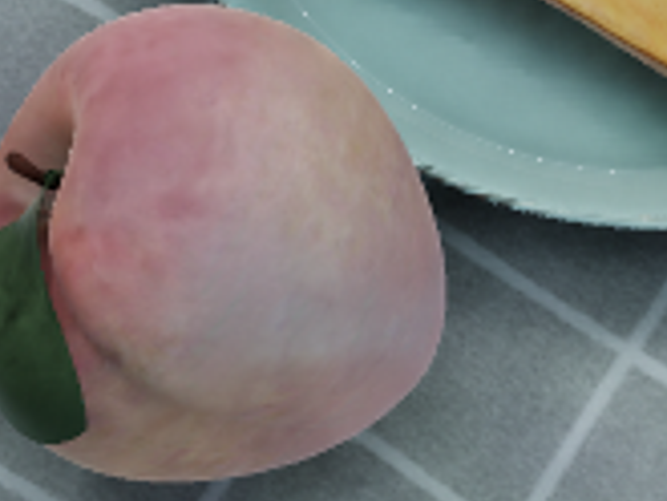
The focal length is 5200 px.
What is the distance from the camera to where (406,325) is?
2.816 feet

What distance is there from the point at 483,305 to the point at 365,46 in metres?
0.050

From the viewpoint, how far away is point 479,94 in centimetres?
91.3

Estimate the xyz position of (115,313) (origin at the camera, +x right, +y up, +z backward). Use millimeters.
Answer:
(-35, -10, -835)

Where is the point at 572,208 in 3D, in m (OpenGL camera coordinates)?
(0.041, 0.007, -0.897)

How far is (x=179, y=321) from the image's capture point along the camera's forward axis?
0.833 metres

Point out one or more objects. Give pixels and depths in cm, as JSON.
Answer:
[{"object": "pink peach", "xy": [232, 301], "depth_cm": 83.2}]

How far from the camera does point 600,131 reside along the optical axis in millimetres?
913

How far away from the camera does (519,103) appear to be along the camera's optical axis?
91.3cm

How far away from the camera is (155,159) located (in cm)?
83.3

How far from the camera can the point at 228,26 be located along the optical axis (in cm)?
85.2

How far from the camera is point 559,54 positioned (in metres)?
0.914
